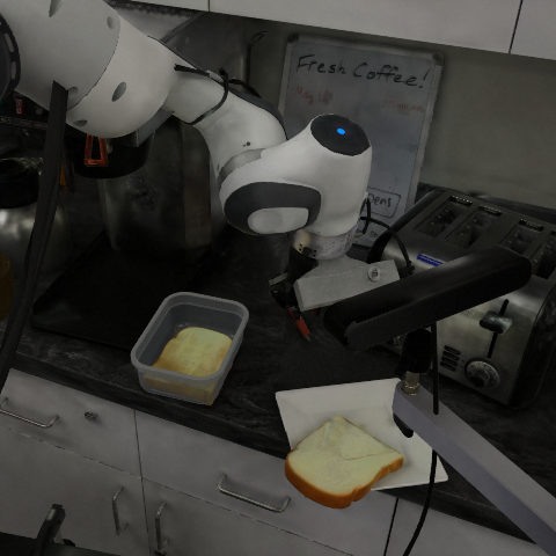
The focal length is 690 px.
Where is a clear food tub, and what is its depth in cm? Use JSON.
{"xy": [168, 324], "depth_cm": 107.1}
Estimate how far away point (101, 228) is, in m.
1.336
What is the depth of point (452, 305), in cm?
52.5
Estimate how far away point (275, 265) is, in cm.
124.9
